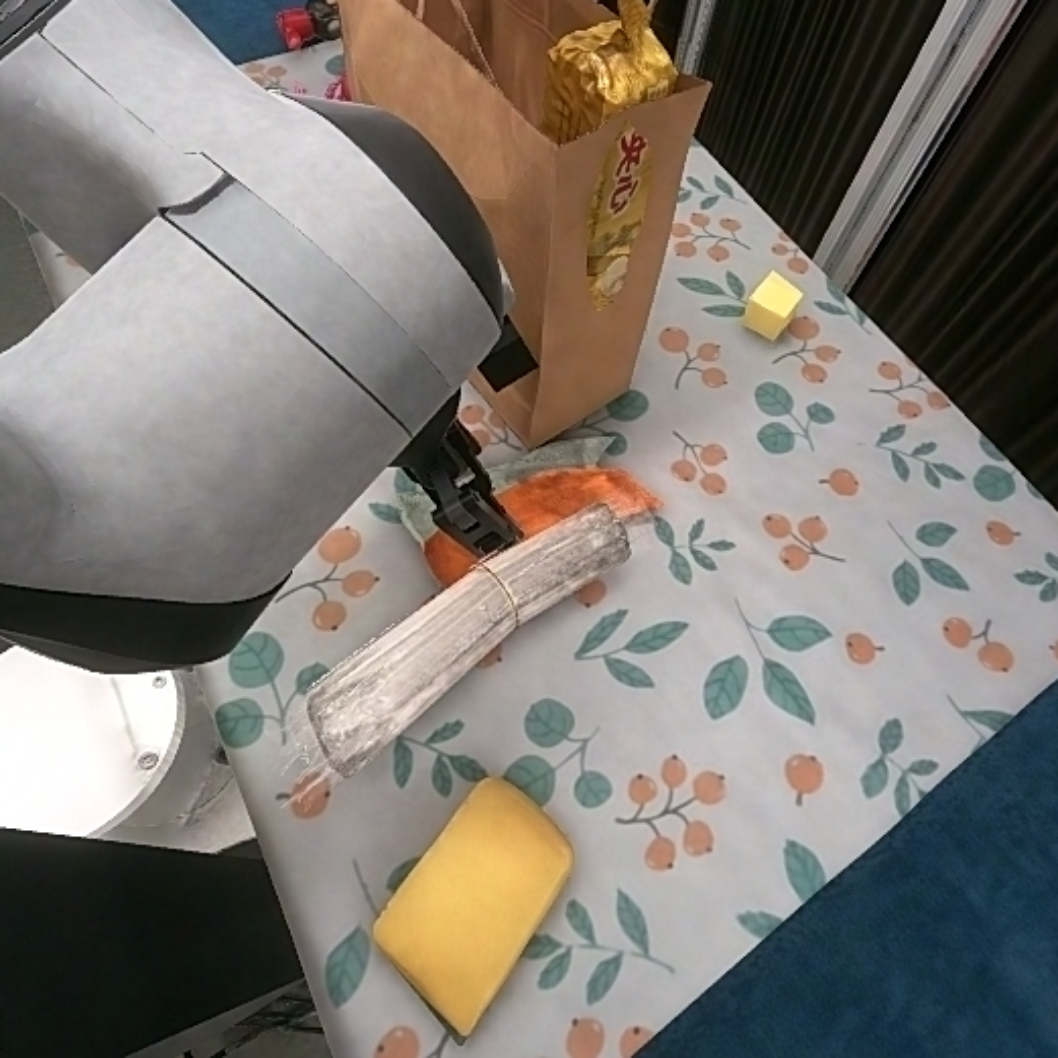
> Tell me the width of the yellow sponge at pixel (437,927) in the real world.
0.069m
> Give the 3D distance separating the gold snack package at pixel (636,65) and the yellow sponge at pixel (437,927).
0.445m
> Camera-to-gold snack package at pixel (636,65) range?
0.360m
